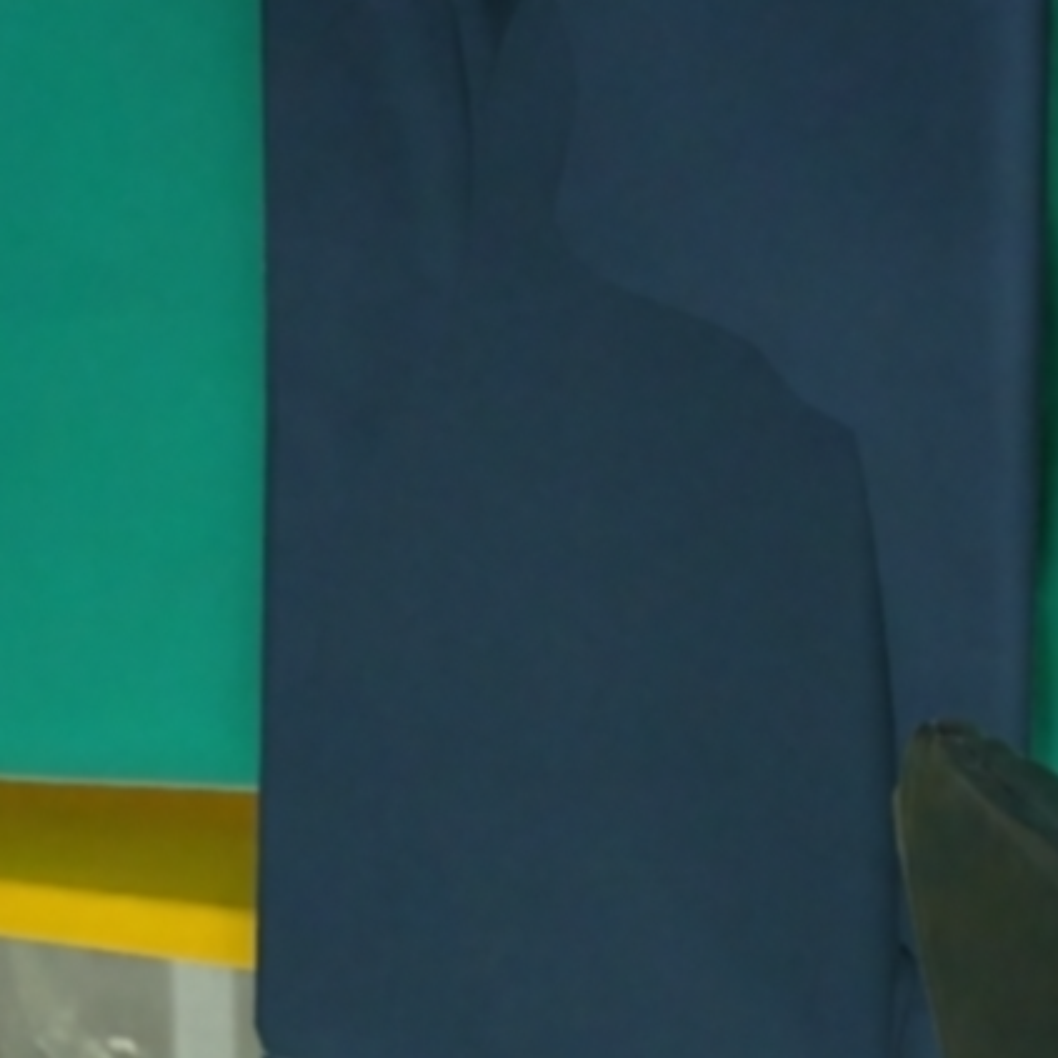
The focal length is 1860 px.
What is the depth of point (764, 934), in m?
0.281
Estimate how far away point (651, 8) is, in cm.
28.5
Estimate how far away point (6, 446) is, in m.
0.344
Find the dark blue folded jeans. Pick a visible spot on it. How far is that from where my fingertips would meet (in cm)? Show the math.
Where the fingertips would meet: at (377, 725), depth ≈ 13.7 cm
Dark blue folded jeans: at (614, 966), depth ≈ 28.9 cm
Ahead = object depth - fingertip depth = 28.9 - 13.7 = 15.2 cm
Right of the fingertips ≈ 2.6 cm
Down from the fingertips ≈ 6.2 cm
Distance = √(ahead² + right² + down²) = √(15.2² + 2.6² + 6.2²) = 16.6 cm
